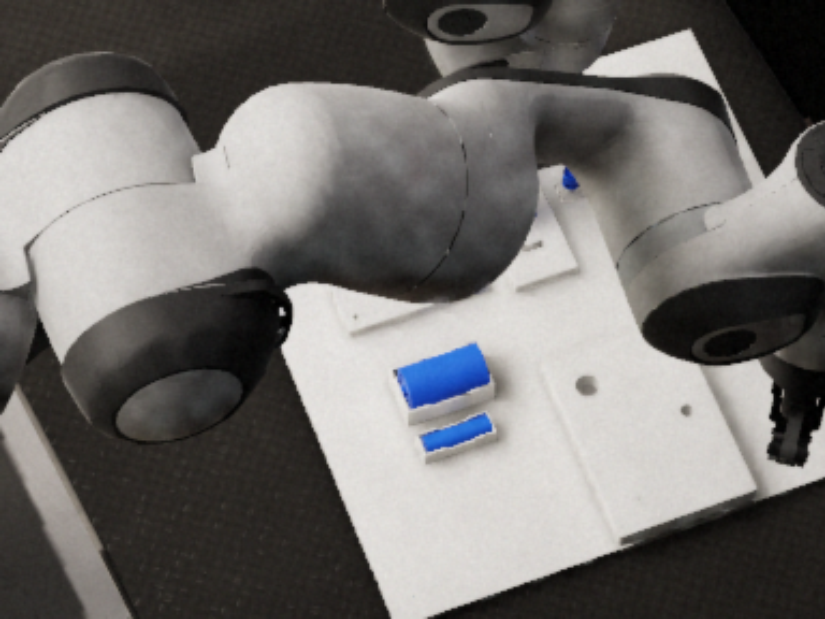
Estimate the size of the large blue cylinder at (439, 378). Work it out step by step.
Real span ≈ 6.2 cm
Edge pixels: (401, 391), (485, 363)
Apparent span = √((485 - 401)² + (391 - 363)²) = 89 px
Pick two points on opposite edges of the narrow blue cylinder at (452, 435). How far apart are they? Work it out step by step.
Real span ≈ 5.2 cm
Edge pixels: (423, 446), (491, 423)
Apparent span = √((491 - 423)² + (446 - 423)²) = 72 px
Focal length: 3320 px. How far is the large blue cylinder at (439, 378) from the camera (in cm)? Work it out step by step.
Distance = focal length · real span / apparent span = 3320 · 6.2 / 89 = 231.3 cm
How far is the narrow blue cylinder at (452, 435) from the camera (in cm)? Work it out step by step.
Distance = focal length · real span / apparent span = 3320 · 5.2 / 72 = 239.8 cm
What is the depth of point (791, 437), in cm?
212.6
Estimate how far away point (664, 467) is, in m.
2.33
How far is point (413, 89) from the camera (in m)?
2.50
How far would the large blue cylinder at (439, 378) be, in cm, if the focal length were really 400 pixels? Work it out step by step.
Distance = focal length · real span / apparent span = 400 · 6.2 / 89 = 27.9 cm
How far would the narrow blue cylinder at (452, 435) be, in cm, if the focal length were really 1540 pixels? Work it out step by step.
Distance = focal length · real span / apparent span = 1540 · 5.2 / 72 = 111.2 cm
